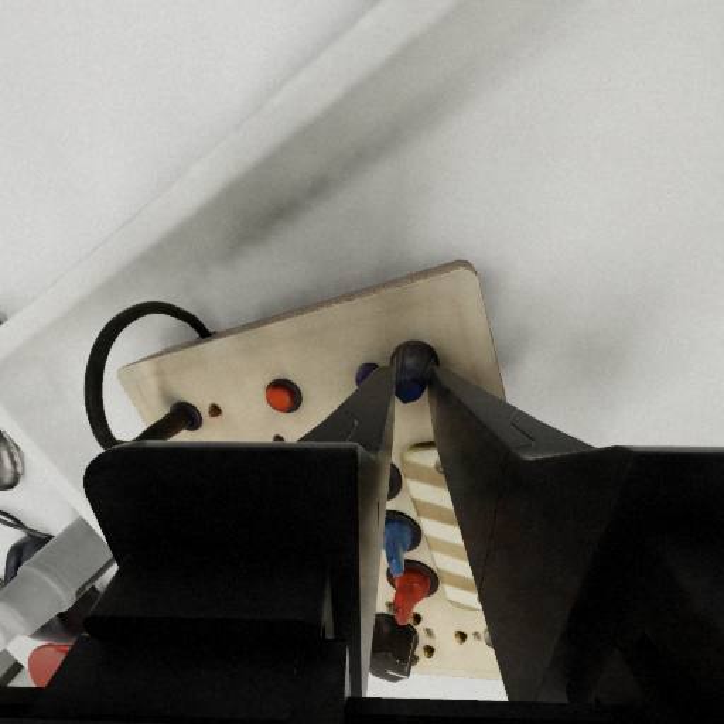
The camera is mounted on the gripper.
Prompt: Which has the lower depth value, the point at [48, 20] or the point at [668, 96]?
Response: the point at [668, 96]

Prompt: i need the depth for the point at [74, 313]
Measure in centimetres.
Response: roughly 16.2cm

Prompt: Please tell me the depth of the point at [471, 153] as seen from the camera. Measure in centimetres.
Response: roughly 12.0cm

Prompt: what is distance of the point at [253, 84] to the camera
Measure in centimetres.
Response: roughly 13.3cm

